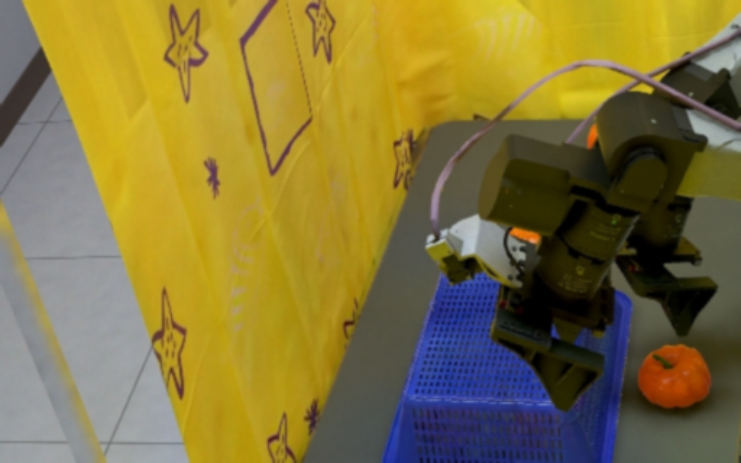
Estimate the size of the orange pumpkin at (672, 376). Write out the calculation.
Actual span ≈ 8.0 cm
Edge pixels: (638, 379), (709, 373)
Span in the image = √((709 − 638)² + (379 − 373)²) = 71 px
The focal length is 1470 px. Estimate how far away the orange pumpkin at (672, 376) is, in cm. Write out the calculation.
Depth = focal length × actual span ÷ span in the image = 1470 × 8.0 ÷ 71 = 165.6 cm
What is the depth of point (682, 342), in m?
1.778
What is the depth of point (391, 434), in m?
1.727
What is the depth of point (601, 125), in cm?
118.6
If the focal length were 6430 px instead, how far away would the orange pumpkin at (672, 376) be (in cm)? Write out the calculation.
Depth = focal length × actual span ÷ span in the image = 6430 × 8.0 ÷ 71 = 724.5 cm
